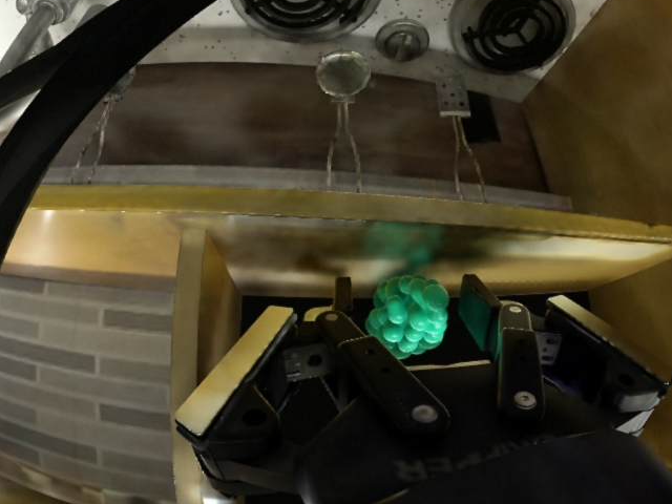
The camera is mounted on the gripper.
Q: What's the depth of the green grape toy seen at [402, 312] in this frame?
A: 15.5 centimetres
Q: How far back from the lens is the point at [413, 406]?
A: 7.3 centimetres
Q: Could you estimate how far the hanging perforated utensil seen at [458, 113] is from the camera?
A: 26.1 centimetres
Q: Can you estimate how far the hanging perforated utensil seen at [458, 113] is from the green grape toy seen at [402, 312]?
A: 19.0 centimetres
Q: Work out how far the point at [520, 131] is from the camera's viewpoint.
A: 35.1 centimetres
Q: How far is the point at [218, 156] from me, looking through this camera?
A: 28.1 centimetres
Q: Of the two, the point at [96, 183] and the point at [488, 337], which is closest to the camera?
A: the point at [488, 337]
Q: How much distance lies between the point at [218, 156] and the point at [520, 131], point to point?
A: 33.0 centimetres
